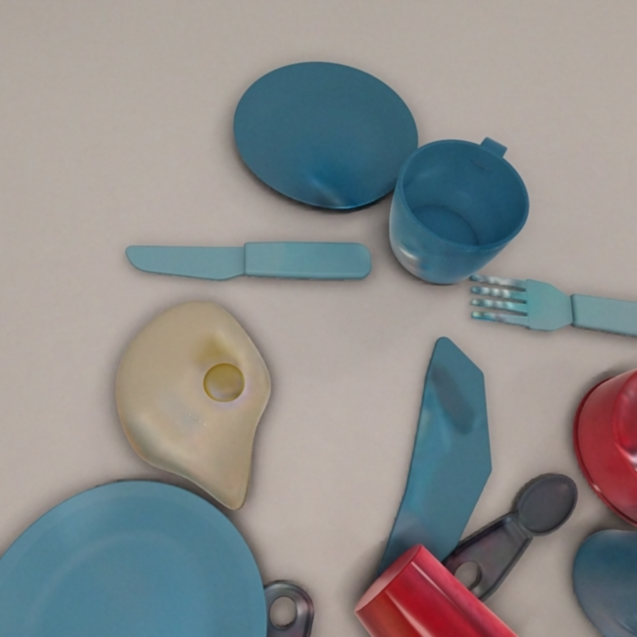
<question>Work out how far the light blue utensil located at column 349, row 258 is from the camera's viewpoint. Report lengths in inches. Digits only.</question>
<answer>10.1</answer>
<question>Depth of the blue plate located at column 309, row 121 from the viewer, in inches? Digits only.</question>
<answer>11.5</answer>
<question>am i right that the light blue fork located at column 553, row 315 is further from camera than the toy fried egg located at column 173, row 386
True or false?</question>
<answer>true</answer>
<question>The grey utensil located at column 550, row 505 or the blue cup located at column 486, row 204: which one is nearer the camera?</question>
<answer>grey utensil</answer>
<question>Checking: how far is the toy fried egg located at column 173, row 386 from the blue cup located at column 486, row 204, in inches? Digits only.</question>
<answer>6.7</answer>
